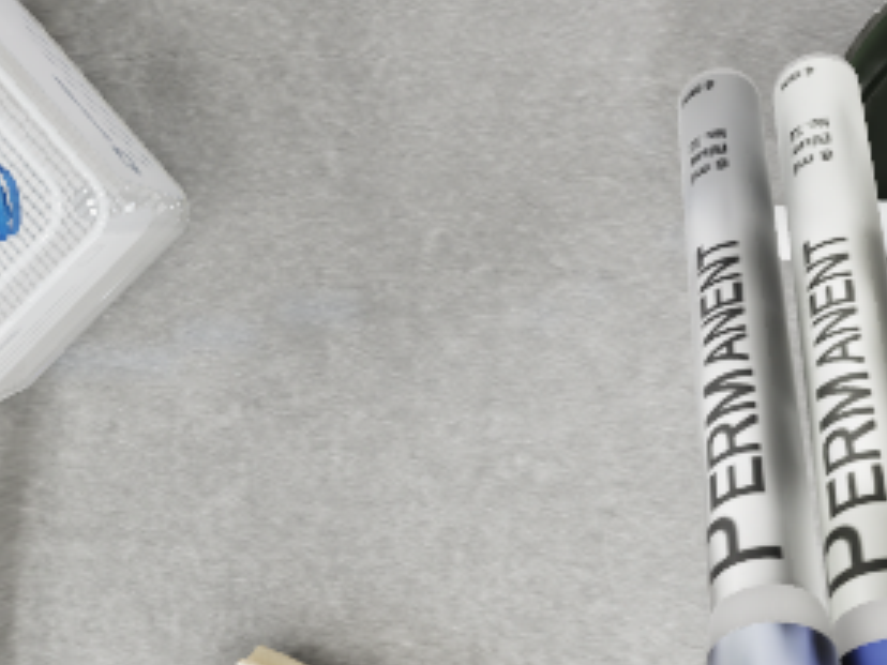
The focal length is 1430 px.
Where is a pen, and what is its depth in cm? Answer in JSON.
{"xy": [731, 171], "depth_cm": 22.5}
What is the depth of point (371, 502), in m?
0.432
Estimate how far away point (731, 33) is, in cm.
38.7
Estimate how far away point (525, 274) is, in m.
0.410
